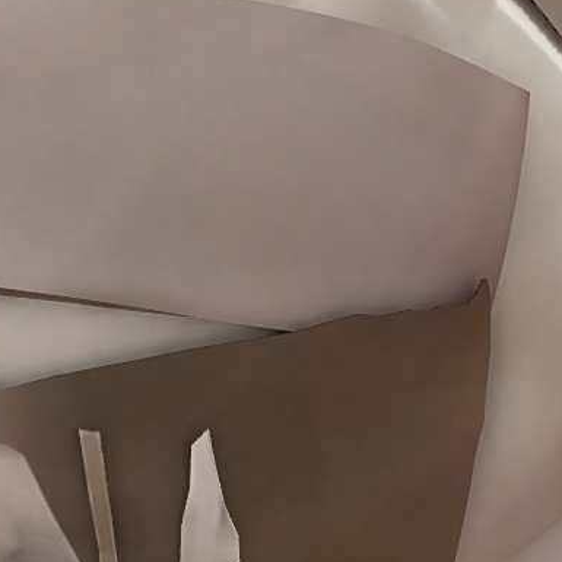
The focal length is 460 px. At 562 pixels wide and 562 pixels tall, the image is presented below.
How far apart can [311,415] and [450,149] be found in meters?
0.086

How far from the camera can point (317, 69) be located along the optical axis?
0.114m

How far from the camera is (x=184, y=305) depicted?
11.9cm

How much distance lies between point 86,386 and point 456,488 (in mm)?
131

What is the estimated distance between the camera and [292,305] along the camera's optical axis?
125 mm

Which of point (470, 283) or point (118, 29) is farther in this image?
point (470, 283)

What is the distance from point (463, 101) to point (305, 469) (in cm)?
11.9

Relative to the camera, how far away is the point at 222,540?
5.30 inches

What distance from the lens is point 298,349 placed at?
0.125 metres

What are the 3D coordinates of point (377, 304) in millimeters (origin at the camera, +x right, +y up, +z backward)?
(27, -6, -130)

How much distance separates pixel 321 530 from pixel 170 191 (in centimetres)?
11.9

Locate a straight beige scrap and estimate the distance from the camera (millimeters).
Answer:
(98, 513), 124 millimeters

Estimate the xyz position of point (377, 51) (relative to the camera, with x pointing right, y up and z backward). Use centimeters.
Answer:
(2.8, 6.2, -11.6)

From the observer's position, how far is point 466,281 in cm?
13.4

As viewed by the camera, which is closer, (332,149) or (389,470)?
(332,149)

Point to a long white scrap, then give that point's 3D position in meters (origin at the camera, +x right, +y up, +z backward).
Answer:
(213,524), at (-0.019, -0.077, -0.132)

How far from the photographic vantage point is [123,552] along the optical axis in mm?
131

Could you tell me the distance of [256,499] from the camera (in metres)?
0.135
